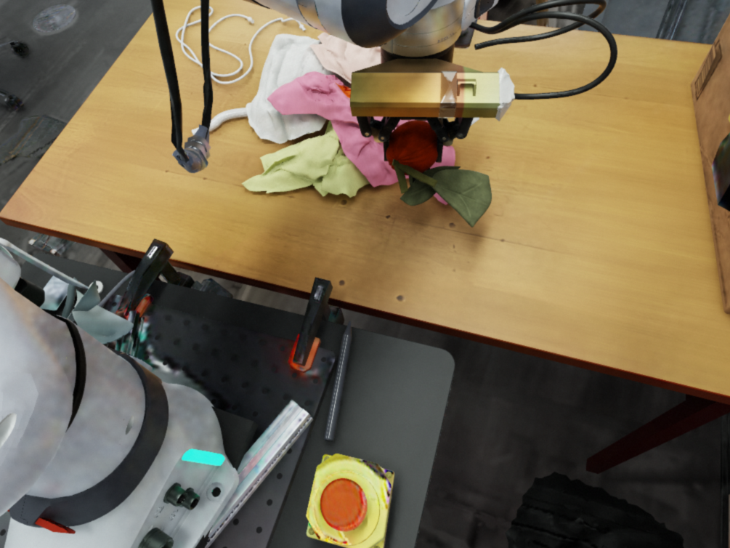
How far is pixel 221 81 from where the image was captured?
0.896 metres

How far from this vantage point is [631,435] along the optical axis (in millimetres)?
1052

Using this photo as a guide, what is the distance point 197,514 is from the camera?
1.554 feet

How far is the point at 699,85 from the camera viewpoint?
2.503 feet

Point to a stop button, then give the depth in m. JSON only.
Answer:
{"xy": [346, 502], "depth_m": 0.427}

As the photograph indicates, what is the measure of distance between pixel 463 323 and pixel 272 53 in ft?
1.701

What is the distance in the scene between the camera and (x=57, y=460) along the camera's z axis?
0.310 metres

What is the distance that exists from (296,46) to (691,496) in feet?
4.526

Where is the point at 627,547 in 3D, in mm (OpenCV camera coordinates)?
(621, 648, 1222)

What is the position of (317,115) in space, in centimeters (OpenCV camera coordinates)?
(-7.1, -23.9, 78.1)

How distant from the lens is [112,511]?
393 mm

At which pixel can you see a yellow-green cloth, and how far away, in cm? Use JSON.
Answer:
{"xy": [316, 166], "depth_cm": 74.4}

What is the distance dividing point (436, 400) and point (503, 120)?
465mm

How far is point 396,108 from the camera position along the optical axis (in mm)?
466

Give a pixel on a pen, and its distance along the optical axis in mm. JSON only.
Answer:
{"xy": [346, 341], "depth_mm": 595}

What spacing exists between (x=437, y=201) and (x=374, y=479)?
1.332ft

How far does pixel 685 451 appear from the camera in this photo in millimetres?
1340

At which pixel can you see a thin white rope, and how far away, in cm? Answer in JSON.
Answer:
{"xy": [259, 30], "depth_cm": 95.0}

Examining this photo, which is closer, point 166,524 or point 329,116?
point 166,524

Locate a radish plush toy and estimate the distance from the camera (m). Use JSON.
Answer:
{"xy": [418, 139], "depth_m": 0.615}

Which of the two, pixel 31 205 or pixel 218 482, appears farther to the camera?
pixel 31 205

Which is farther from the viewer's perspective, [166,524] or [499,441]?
[499,441]
